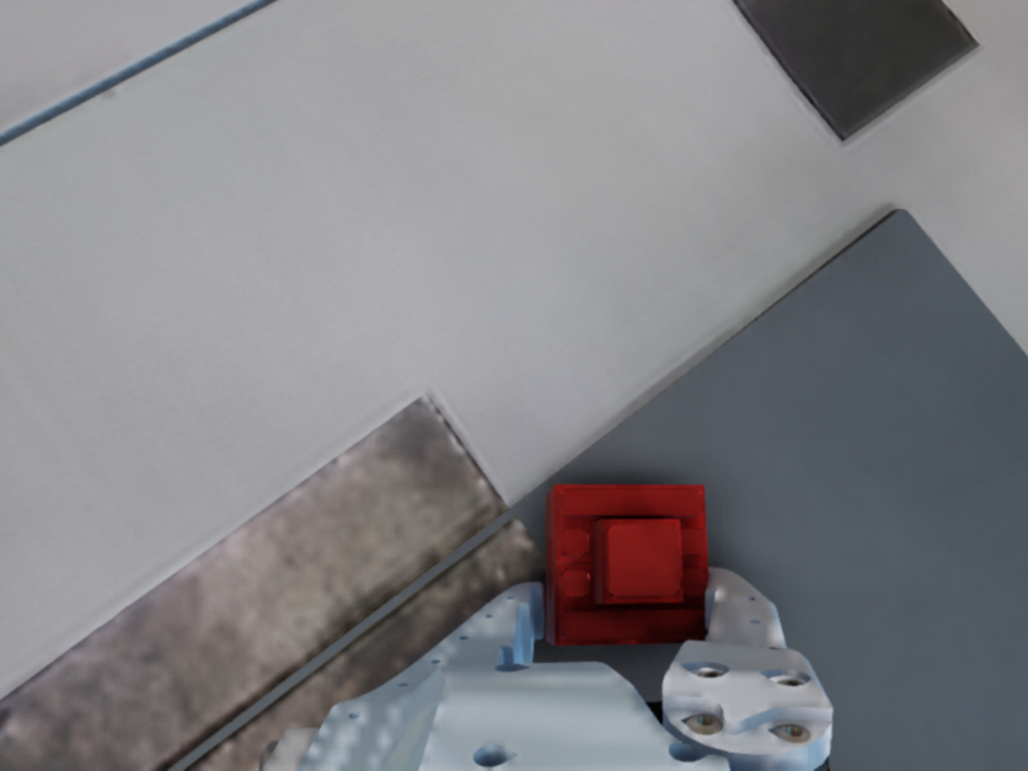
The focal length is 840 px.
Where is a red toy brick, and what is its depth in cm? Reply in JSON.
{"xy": [627, 573], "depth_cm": 15.9}
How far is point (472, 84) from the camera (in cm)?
21.7
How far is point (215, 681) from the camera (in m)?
0.176
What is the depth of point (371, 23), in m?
0.216
